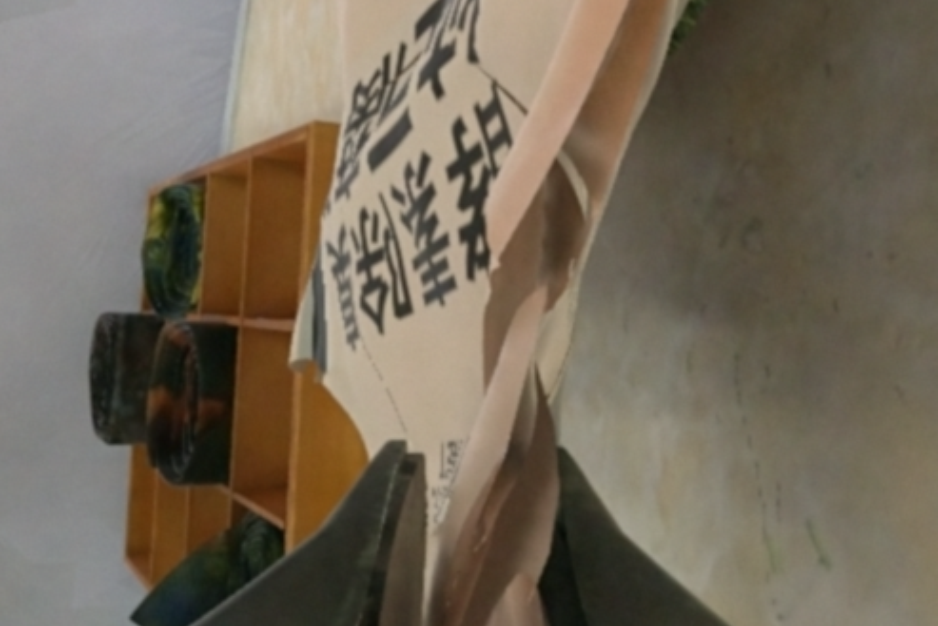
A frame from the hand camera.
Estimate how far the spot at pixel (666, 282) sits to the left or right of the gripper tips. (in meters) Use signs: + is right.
0.054
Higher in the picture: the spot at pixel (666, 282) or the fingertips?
the spot at pixel (666, 282)
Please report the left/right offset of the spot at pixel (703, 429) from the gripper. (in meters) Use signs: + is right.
0.062
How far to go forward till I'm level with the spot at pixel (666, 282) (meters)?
0.138
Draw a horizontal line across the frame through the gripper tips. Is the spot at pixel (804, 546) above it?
no
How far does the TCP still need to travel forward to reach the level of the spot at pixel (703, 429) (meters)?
0.096
